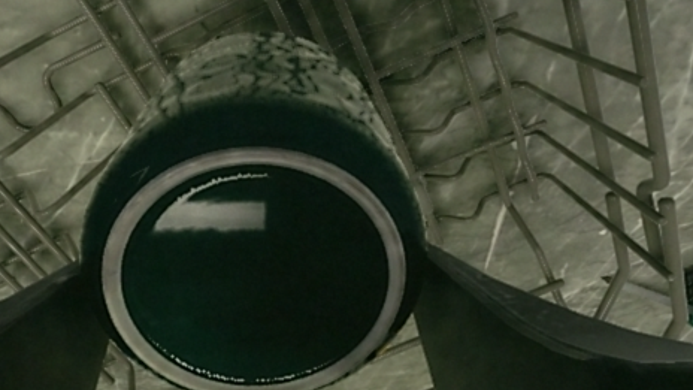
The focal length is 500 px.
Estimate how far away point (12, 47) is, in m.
0.222
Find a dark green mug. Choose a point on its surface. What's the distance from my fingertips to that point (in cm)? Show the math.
Where the fingertips would meet: pixel (261, 244), depth ~ 13.9 cm
Dark green mug: pixel (253, 215), depth ~ 10.8 cm
Forward = object depth - fingertip depth = 10.8 - 13.9 = -3.1 cm
Right of the fingertips ~ 0.2 cm
Down from the fingertips ~ -1.1 cm
Straight-line distance = sqrt(forward**2 + right**2 + down**2) = sqrt((-3.1)**2 + 0.2**2 + (-1.1)**2) = 3.3 cm
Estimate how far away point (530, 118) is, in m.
0.266
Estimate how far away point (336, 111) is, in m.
0.111
